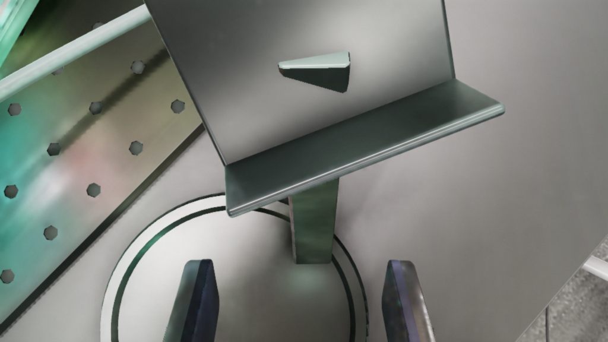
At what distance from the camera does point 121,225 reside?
7.68 inches

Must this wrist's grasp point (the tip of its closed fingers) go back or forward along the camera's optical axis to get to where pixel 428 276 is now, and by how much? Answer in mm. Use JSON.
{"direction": "forward", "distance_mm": 61}

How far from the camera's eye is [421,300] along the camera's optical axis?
0.358 feet

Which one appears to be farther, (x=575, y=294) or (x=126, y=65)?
(x=575, y=294)

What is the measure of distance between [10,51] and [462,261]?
22.1cm

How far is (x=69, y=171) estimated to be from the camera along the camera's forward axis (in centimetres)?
18.7

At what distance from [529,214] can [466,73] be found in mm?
69

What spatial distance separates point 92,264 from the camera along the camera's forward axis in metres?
0.194

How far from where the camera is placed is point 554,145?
195 mm

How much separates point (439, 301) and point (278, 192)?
0.134 m

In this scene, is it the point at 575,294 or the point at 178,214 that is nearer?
the point at 178,214

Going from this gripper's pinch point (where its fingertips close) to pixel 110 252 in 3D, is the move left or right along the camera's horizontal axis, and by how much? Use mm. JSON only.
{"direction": "left", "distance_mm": 86}

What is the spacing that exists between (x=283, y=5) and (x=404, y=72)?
32 mm

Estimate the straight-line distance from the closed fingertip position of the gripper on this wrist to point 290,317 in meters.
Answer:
0.064

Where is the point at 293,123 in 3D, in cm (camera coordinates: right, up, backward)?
(-0.2, 1.1, -10.1)

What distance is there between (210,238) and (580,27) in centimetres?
19.3

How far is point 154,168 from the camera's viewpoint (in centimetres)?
18.6

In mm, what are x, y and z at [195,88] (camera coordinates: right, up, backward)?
(-23, 18, -93)

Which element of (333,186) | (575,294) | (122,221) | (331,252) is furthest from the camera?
(575,294)

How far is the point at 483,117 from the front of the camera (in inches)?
3.40

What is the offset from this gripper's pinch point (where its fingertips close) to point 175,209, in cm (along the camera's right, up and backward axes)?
(-5.4, 1.3, -5.6)

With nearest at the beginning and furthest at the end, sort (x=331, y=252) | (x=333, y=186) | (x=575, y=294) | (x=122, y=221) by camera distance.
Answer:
(x=333, y=186)
(x=331, y=252)
(x=122, y=221)
(x=575, y=294)

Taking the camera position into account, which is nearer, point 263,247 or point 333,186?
point 333,186

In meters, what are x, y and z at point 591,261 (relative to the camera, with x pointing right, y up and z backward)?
(0.535, -0.168, -0.806)

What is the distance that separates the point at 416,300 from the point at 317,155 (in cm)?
4.7

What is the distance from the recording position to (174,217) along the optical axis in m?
0.185

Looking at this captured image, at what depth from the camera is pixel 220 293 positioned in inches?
7.30
